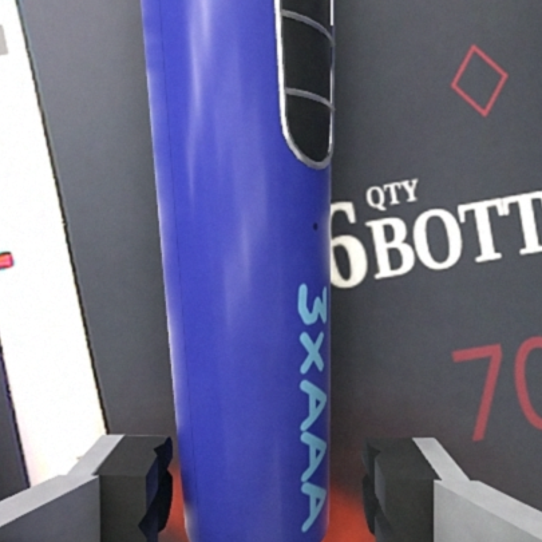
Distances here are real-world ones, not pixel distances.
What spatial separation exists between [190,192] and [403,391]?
7.9 cm

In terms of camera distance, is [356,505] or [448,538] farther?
[356,505]

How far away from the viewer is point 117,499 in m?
0.070

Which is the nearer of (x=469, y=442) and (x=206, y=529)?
(x=206, y=529)

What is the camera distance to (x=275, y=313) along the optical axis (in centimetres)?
6.8

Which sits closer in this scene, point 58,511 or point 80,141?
point 58,511

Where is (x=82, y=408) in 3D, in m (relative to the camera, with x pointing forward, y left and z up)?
(0.108, 0.053, -0.038)

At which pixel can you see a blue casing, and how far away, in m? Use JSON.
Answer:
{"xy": [249, 98], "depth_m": 0.062}

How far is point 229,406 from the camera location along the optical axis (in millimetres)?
70

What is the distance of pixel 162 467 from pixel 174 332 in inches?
1.13

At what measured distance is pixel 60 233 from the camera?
103 mm

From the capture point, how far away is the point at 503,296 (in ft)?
0.343

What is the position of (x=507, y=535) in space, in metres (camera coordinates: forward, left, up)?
(0.058, -0.033, -0.037)

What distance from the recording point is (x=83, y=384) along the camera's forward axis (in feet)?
0.351

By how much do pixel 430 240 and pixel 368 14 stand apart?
6.2 centimetres

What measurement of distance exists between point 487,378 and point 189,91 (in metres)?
0.103

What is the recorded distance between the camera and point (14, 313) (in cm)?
10.5

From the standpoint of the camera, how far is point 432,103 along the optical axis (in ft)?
0.329
